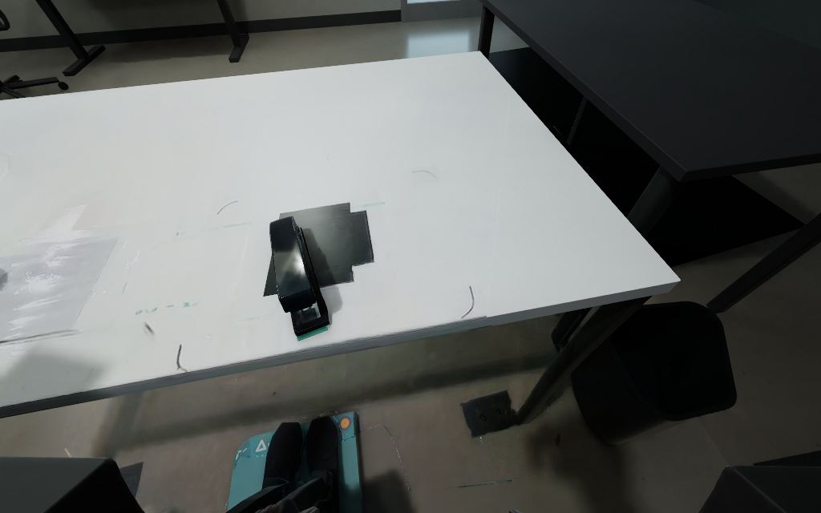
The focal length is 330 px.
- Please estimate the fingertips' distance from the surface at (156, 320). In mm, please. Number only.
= 404
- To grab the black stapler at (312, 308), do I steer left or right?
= left
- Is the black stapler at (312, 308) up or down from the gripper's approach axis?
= down
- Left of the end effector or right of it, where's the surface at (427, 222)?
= right
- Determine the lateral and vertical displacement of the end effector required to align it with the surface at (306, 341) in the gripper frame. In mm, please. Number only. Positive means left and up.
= [+121, -46]
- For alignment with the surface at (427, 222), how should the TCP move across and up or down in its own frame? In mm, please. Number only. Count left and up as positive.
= [-19, +71]
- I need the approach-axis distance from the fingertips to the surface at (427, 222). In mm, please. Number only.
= 384
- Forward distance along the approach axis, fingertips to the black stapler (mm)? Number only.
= 260
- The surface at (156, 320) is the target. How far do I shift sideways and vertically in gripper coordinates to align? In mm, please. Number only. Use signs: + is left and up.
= [+307, -31]
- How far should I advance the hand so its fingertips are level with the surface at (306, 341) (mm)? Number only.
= 237
